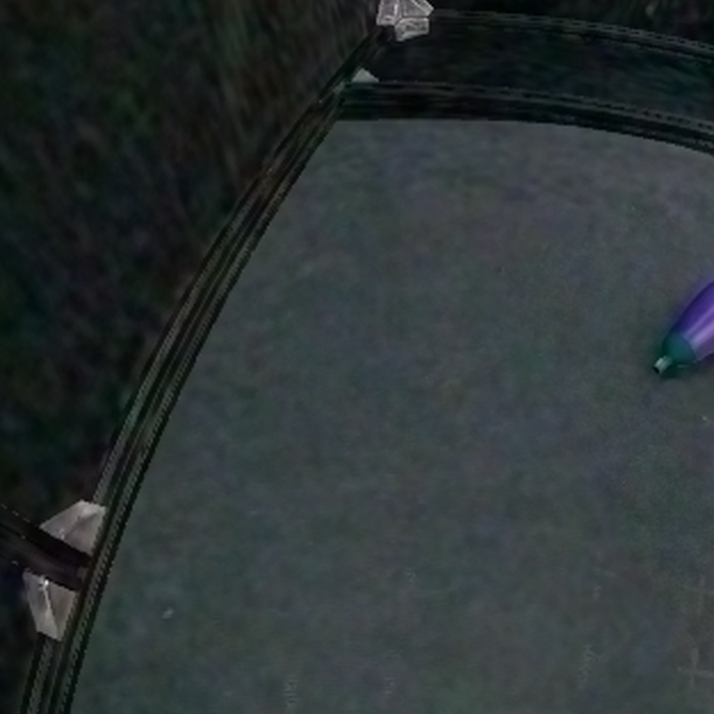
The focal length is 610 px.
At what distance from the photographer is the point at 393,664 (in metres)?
0.247

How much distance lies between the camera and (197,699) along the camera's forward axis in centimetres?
25.6

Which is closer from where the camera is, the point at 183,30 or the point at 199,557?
the point at 199,557

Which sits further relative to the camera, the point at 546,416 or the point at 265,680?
the point at 546,416

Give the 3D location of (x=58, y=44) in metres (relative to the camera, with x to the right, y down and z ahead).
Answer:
(-0.163, -0.170, 0.272)

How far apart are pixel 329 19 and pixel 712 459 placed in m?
0.499

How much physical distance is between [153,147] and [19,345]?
14.3 centimetres

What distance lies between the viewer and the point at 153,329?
0.385m

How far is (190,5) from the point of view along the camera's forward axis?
13.13 inches

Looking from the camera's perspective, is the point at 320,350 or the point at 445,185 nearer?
the point at 320,350

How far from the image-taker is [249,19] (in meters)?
0.413

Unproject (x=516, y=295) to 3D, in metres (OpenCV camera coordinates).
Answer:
(0.094, -0.039, 0.355)

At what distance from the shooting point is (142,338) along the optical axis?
1.235ft

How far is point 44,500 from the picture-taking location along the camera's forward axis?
307 millimetres

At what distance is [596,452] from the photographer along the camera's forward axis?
0.286 metres

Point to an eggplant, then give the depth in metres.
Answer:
(703, 318), 0.289 metres

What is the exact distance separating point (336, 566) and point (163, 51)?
0.310m

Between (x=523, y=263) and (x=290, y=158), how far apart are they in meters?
0.199
